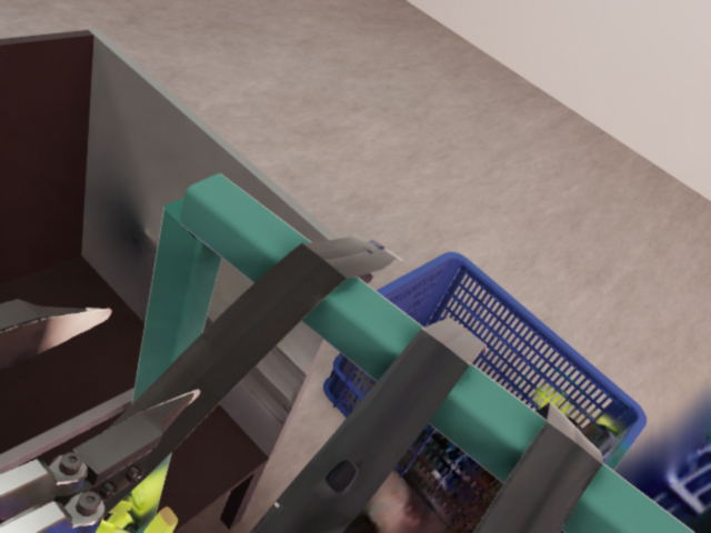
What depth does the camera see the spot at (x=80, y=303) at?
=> The spot at (x=80, y=303) sits about 1.232 meters away.
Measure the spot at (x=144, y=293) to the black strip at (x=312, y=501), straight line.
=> About 0.993 meters.
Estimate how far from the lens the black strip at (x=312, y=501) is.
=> About 0.286 meters from the camera.
